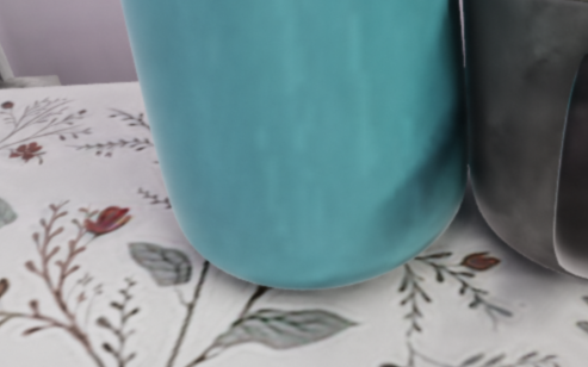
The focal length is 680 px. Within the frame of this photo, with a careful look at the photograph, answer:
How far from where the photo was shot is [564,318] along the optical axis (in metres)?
0.186

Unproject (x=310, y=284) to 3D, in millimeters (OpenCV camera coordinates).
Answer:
(5, 29, 196)

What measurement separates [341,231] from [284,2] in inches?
2.57

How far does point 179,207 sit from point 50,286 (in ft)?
0.188

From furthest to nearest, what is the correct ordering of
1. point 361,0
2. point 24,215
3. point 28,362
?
point 24,215 > point 28,362 > point 361,0

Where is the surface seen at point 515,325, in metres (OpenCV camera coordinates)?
(0.060, 0.038, 0.186)

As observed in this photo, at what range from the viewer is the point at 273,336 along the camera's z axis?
19.5 centimetres

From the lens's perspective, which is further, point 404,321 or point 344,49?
point 404,321

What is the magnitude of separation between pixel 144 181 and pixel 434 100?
0.132 metres

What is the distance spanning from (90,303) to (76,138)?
107 millimetres

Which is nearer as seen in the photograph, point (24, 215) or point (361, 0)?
point (361, 0)

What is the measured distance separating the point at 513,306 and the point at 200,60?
10.9 cm

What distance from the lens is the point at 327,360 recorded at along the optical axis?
0.186 meters

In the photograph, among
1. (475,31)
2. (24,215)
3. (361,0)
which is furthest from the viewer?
(24,215)

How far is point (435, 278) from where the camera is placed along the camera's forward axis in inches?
8.03

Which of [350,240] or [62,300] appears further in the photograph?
[62,300]

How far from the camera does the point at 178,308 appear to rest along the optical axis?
0.210m

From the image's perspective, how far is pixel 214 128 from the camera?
0.558 feet

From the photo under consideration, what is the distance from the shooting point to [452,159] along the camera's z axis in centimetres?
19.4

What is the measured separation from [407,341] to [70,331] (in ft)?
0.329

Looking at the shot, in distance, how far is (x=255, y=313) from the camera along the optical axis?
20.3 cm

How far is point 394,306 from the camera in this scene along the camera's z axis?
0.648 feet

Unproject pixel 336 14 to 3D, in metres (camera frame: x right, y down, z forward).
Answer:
(0.010, -0.038, 0.151)
